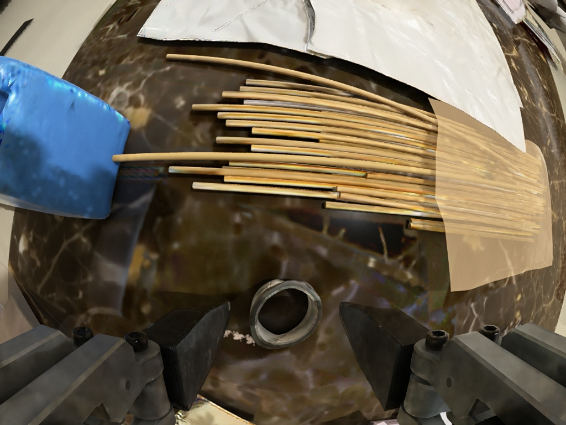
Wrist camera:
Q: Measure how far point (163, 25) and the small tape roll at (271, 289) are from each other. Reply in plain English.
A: Straight line: 173 mm.
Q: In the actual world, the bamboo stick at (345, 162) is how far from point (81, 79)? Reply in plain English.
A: Looks like 184 mm.
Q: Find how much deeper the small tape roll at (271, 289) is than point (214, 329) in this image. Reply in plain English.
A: By about 26 mm.
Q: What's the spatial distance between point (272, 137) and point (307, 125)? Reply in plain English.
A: My estimate is 19 mm.
